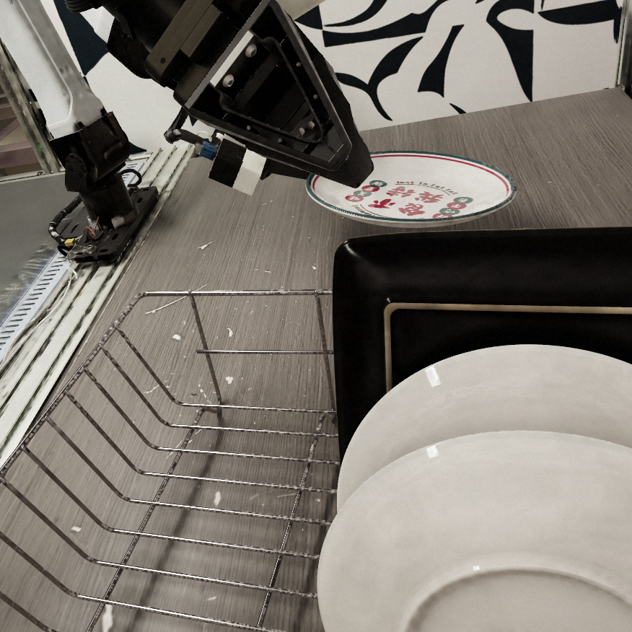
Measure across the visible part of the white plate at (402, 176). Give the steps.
True size: about 19.9 cm
Opposite edges: (306, 189), (516, 189)
Apparent size = 516 - 306 = 210 px
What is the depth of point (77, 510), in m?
0.496
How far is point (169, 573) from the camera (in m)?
0.402
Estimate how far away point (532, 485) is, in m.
0.229
